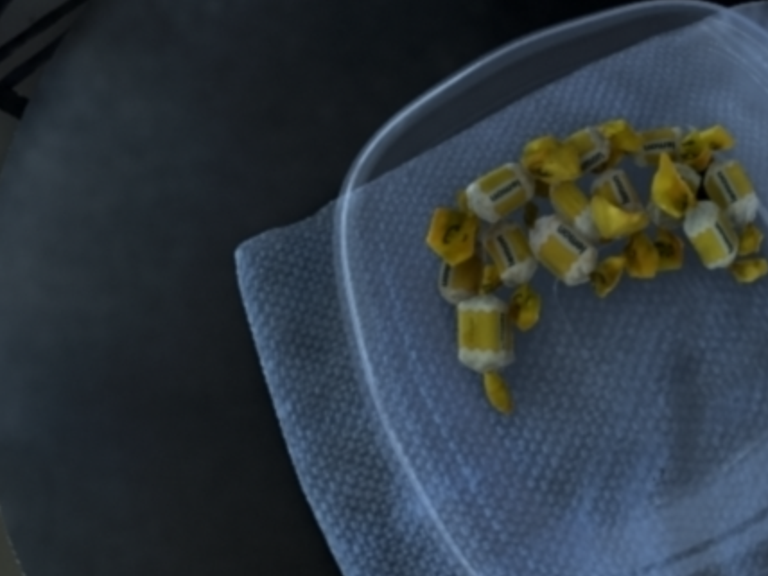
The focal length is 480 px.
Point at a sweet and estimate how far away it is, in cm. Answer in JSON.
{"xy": [553, 239], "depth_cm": 16.7}
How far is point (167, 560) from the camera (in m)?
0.178
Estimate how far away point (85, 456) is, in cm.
20.8
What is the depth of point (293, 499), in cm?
17.8
